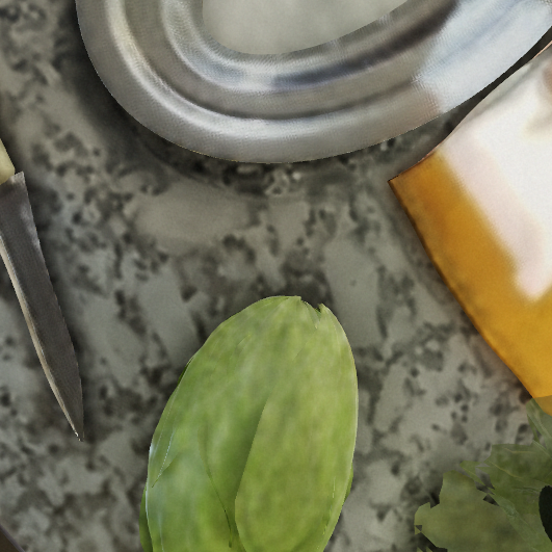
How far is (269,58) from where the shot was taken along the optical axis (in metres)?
0.19

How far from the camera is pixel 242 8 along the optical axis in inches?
7.40

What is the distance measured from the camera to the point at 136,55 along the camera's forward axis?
0.567 feet

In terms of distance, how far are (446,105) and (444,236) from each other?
1.95 inches

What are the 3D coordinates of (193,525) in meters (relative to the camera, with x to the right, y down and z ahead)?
(-0.025, 0.075, 0.149)

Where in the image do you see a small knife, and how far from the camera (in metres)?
(34, 290), 0.183 metres

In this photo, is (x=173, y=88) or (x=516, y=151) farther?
(x=516, y=151)

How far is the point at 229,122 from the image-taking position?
17.9 centimetres

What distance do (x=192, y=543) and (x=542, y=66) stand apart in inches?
8.50

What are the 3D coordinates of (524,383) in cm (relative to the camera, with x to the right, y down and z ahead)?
(10.9, 4.7, 22.1)

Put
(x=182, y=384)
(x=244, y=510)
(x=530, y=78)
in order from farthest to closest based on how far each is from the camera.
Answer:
(x=530, y=78), (x=182, y=384), (x=244, y=510)

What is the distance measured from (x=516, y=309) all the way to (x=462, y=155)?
0.07 m

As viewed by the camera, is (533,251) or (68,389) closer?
(68,389)

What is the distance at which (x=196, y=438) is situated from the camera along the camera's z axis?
154 mm

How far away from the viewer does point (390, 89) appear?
189mm

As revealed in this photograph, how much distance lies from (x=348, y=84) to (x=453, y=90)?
0.129 feet

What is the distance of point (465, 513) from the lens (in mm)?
208

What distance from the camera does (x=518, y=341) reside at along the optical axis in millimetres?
215
